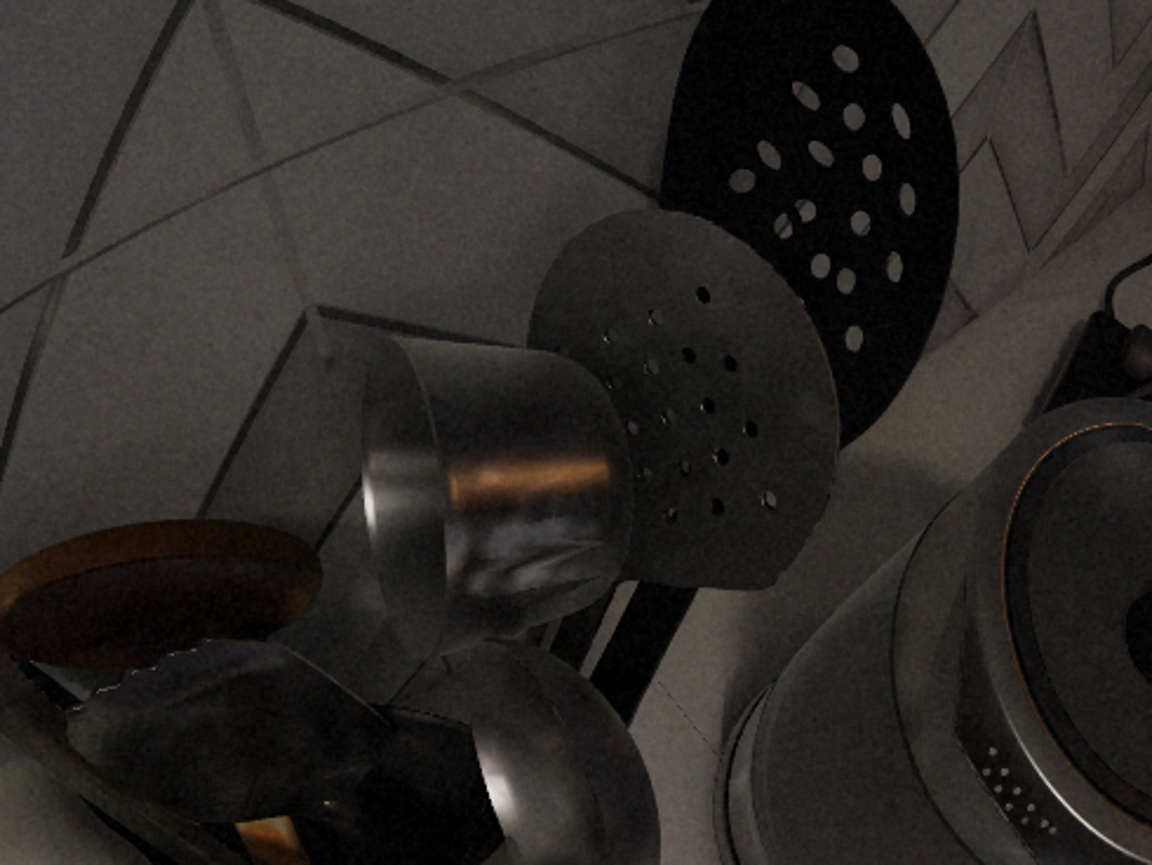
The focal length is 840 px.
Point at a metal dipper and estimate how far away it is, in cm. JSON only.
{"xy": [471, 539], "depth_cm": 13.8}
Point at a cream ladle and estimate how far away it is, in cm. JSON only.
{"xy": [41, 849], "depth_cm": 18.6}
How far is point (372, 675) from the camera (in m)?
0.34
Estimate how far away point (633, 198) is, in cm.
21.5
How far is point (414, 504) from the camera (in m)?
0.20
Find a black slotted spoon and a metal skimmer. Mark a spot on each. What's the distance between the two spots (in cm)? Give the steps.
Black slotted spoon: pixel (727, 66), depth ≈ 15.2 cm
Metal skimmer: pixel (800, 459), depth ≈ 15.0 cm
Difference in the image plane ≈ 7.8 cm
Depth difference = 15.2 − 15.0 = 0.2 cm
Straight-line distance = √(difference in the image plane² + depth difference²) = √(7.8² + 0.2²) = 7.8 cm
